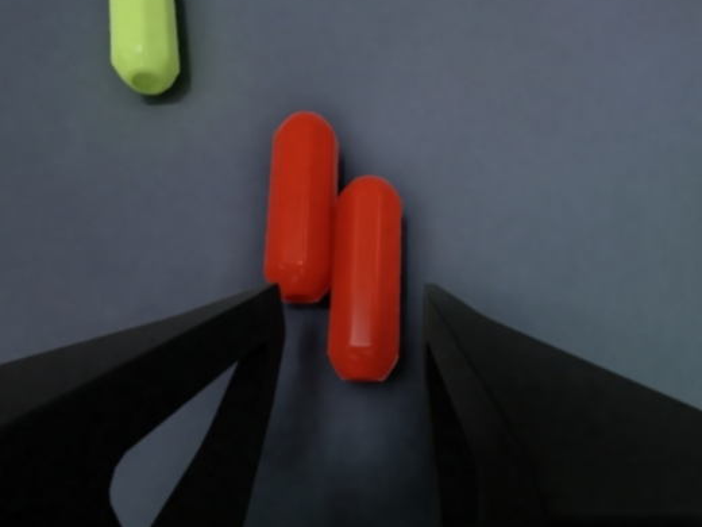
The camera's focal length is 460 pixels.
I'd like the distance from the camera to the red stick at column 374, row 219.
approx. 12.0cm

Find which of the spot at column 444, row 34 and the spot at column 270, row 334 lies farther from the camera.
the spot at column 444, row 34

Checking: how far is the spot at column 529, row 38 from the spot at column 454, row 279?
approx. 9.2cm

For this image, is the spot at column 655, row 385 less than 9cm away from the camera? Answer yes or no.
no

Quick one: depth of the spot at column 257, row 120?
approx. 15.5cm

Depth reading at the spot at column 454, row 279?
approx. 13.1cm

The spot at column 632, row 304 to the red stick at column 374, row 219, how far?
approx. 7.7cm

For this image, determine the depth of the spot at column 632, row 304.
approx. 12.4cm

